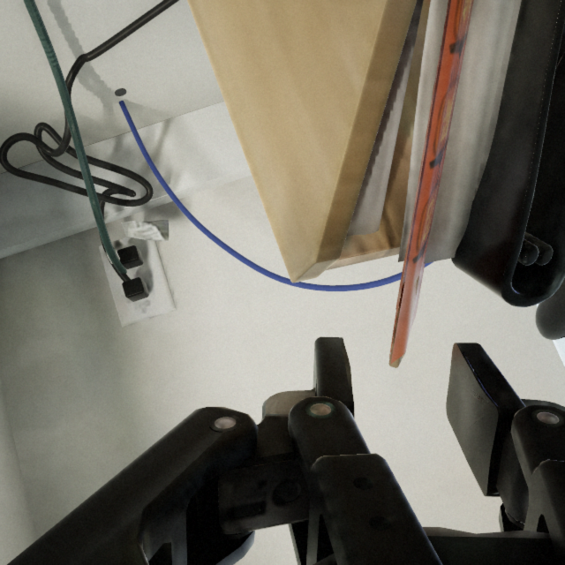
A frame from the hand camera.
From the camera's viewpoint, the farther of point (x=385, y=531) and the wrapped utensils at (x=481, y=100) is the wrapped utensils at (x=481, y=100).
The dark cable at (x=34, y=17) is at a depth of 22 inches.
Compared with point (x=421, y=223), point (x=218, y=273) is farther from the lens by 25 inches.
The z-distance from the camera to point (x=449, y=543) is 4 inches.
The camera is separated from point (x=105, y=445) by 30 inches.
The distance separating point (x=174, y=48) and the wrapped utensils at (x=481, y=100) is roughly 24 inches.
